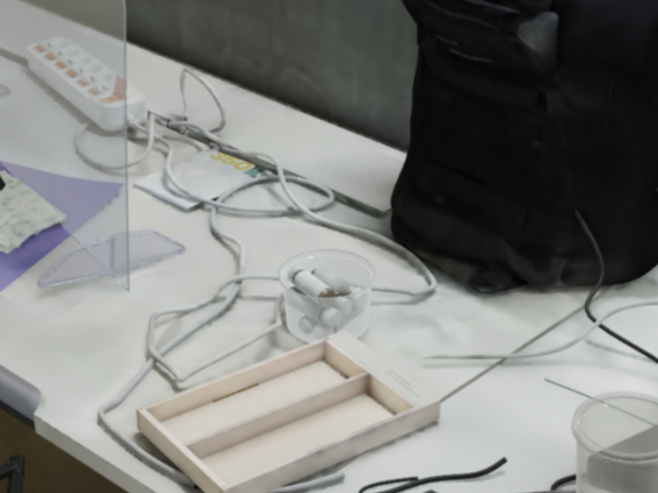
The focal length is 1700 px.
1. Does the wooden tray @ [297, 432] appear closer to the camera than the cloth @ [12, 225] in this picture?
yes
2. Which one is farther, camera-wise: the spot at [14, 421] or the light grey cable @ [252, 209]?
the spot at [14, 421]
3. does the camera sit more than 1 meter from the spot at [12, 285]
yes
4. What's the distance to the spot at [407, 14] from the camera position?
2.36 meters
5. What is the direct line distance between the spot at [369, 418] and the light grey cable @ [252, 209]?
0.50 meters
6. depth from camera for the spot at [516, 394]
1.92 meters
